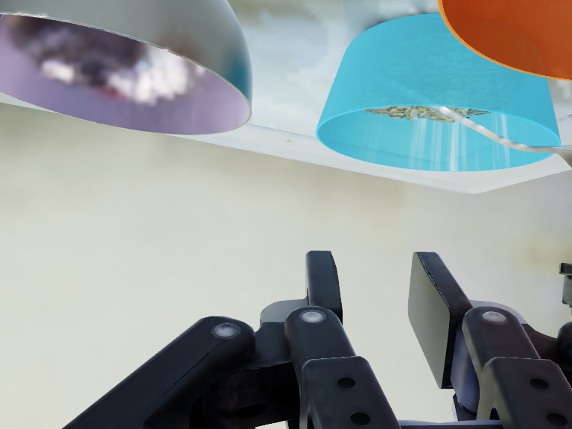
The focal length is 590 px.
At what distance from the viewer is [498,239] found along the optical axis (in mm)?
718

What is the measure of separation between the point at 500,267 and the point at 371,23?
0.511 m

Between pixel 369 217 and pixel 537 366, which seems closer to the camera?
pixel 537 366

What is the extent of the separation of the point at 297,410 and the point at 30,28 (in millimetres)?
222

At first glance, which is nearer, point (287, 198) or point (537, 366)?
point (537, 366)

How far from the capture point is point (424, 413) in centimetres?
67.4

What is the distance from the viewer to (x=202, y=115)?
11.26 inches

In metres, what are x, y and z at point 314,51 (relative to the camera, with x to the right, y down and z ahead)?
(0.016, -0.089, 0.322)

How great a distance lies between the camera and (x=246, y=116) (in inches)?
9.89

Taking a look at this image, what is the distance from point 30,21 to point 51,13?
10.1 cm

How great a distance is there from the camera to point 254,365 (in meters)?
0.118

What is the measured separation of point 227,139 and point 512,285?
39.6 centimetres

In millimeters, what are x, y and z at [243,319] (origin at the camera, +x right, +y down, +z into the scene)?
(-47, 114, 638)

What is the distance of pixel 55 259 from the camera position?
1.972 feet

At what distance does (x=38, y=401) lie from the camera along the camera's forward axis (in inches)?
22.98

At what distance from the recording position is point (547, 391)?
3.76 inches
